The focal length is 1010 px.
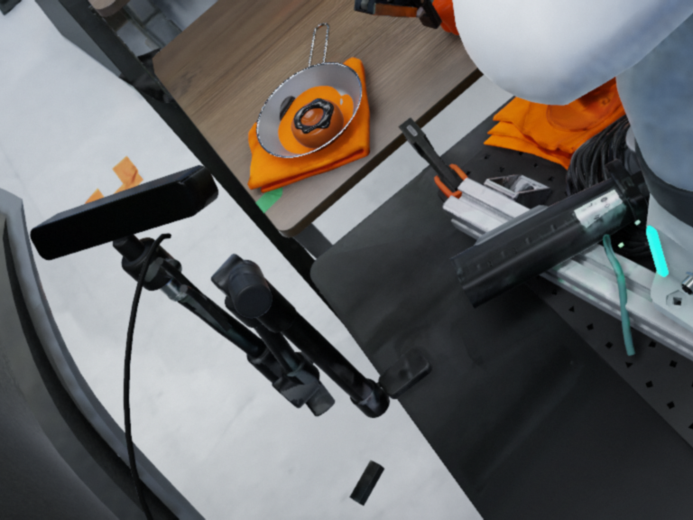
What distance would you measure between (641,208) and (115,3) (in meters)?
0.767

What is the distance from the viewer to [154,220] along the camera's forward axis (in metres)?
0.755

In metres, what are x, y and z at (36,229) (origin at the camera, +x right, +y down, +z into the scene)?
(-0.249, -0.024, 0.815)

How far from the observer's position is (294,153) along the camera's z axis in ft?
3.787

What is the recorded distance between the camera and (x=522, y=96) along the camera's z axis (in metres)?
0.550

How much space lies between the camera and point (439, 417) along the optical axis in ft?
2.966

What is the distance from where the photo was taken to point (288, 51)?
4.240ft

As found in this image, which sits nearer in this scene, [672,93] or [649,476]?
[672,93]

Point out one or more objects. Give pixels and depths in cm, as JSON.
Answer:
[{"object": "bar clamp", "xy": [450, 174], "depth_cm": 100.6}, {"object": "black cylinder", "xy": [540, 242], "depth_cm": 85.0}, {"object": "silver pan", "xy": [292, 86], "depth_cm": 120.2}]

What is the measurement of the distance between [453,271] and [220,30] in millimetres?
588

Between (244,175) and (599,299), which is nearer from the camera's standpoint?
(599,299)

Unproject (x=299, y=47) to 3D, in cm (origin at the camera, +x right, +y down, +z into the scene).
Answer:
(-6.0, -27.0, 128.7)

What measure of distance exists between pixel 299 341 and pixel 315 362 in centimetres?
3.7

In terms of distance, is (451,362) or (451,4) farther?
(451,4)

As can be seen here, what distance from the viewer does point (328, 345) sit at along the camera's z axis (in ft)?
2.809

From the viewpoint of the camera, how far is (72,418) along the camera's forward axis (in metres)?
0.720

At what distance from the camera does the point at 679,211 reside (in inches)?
27.49

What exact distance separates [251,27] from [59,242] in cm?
63.2
